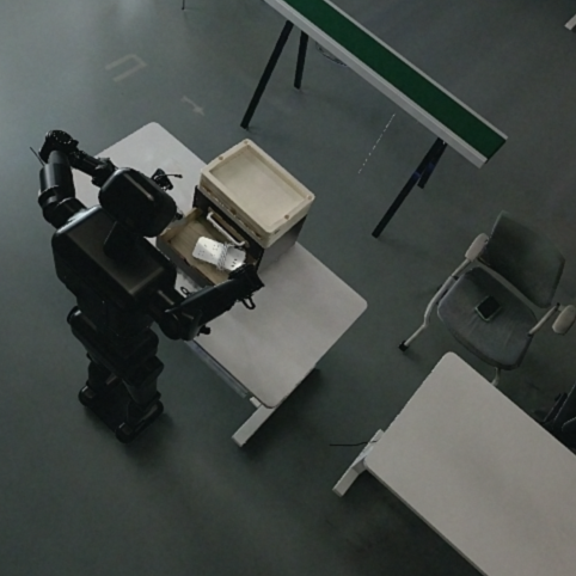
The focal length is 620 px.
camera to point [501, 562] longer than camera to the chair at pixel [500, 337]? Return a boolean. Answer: False
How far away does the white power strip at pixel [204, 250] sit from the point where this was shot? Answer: Around 2.34 m
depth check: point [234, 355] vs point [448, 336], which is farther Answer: Point [448, 336]
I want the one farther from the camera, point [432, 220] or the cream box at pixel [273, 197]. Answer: Point [432, 220]
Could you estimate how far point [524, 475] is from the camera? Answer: Around 2.24 m
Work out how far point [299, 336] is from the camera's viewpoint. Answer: Around 2.32 m
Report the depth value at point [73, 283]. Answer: Around 1.71 m
